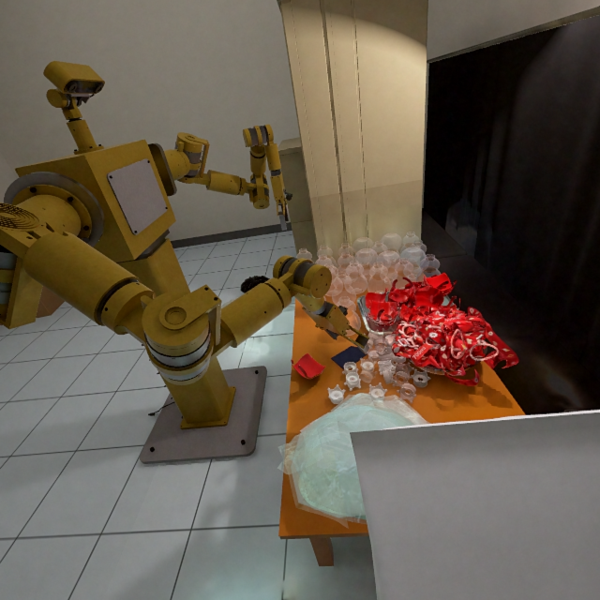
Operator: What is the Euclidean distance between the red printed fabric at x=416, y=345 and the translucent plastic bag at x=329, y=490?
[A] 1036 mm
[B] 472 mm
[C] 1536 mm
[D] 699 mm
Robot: B
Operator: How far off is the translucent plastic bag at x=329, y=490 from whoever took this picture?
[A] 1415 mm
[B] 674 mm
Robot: B
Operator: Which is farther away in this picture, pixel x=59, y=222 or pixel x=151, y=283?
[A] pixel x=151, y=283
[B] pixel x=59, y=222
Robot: A
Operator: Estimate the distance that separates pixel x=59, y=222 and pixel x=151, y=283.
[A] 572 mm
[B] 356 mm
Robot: B
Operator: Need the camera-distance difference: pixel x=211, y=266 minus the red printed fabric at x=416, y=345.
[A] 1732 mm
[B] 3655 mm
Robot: A
